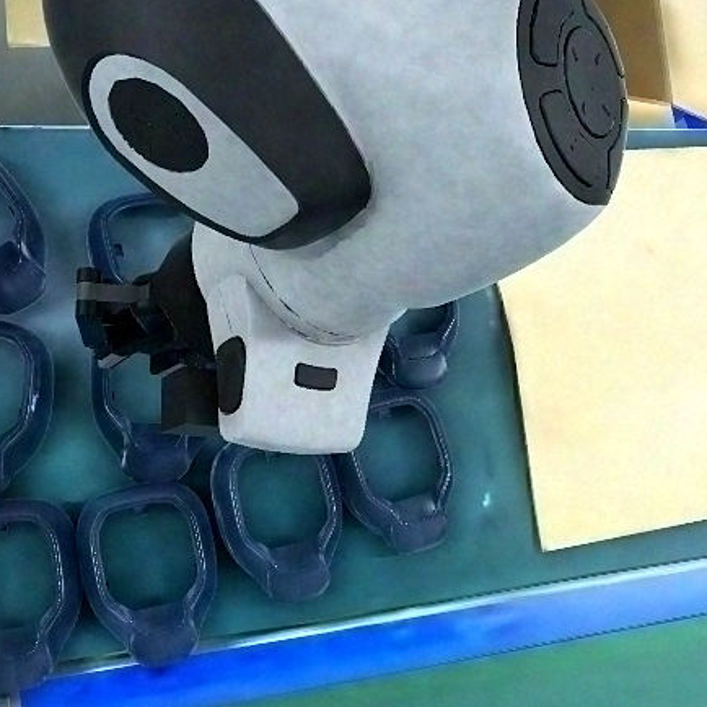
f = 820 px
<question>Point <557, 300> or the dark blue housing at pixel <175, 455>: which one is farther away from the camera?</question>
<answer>Point <557, 300>, it's more distant.</answer>
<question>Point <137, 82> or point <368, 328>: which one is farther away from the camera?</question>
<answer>Point <368, 328>, it's more distant.</answer>
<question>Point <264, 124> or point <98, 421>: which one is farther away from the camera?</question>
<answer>Point <98, 421>, it's more distant.</answer>
